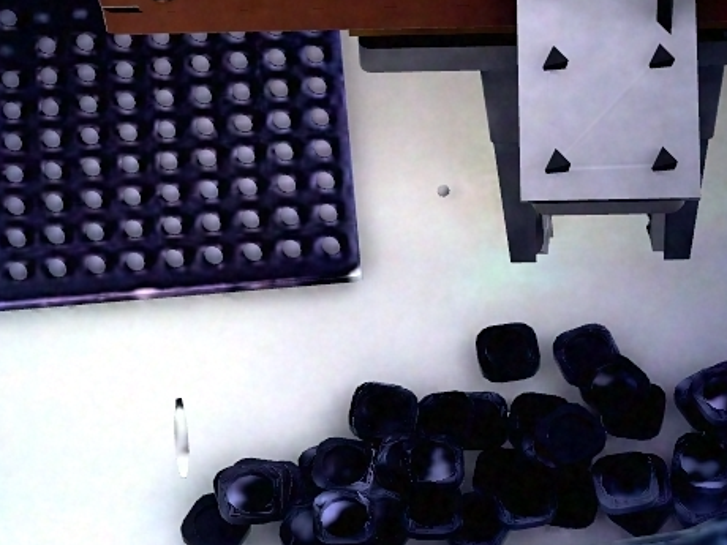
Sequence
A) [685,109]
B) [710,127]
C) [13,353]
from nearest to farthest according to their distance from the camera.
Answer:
[685,109], [710,127], [13,353]

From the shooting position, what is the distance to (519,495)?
0.829 m

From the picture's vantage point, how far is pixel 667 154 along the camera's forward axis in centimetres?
68.8

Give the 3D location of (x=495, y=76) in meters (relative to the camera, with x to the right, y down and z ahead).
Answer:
(0.021, -0.031, 0.733)

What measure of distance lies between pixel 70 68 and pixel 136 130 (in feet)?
0.065

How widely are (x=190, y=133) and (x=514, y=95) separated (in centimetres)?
15.2

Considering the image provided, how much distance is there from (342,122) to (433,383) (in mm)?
60

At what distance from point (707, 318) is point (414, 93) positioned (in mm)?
75

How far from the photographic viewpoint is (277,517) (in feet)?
2.702

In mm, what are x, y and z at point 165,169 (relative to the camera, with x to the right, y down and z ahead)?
(-38, -20, 873)

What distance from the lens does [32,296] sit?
2.816 feet

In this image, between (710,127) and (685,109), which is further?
(710,127)

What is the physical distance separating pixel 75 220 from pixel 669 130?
20.4 centimetres

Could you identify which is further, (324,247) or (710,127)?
(324,247)

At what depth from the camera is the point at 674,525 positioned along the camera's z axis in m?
0.830

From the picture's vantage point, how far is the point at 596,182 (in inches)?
27.14

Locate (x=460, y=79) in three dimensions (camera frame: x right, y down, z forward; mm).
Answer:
(19, -37, 885)

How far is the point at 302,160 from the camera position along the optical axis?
87.3cm

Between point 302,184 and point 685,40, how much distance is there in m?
0.187

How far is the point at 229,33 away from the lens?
35.02 inches

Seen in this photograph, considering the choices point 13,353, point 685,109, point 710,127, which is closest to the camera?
point 685,109

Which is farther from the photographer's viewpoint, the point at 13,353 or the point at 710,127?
the point at 13,353

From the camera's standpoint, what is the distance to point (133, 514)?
83.5 cm
